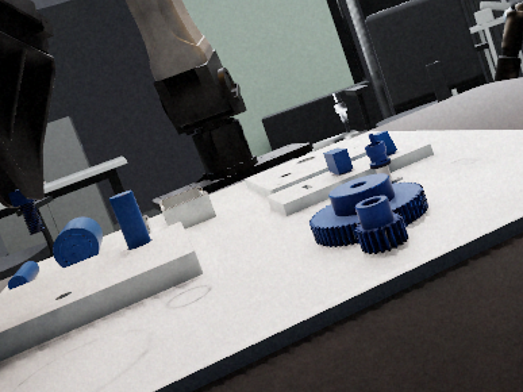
Query: How far should the jaws open to grab the small blue gear at (379, 234) in centimeters?
Result: It measures about 2.2 centimetres.
Query: How far does the small blue gear at (379, 234) sit from the blue rectangular block at (335, 164) in centimeters?
Result: They're about 15.1 centimetres apart.
Query: Which is closer to where the photo was taken from, the blue rectangular block at (335, 164) or the small blue gear at (379, 234)?
Result: I'd say the small blue gear.
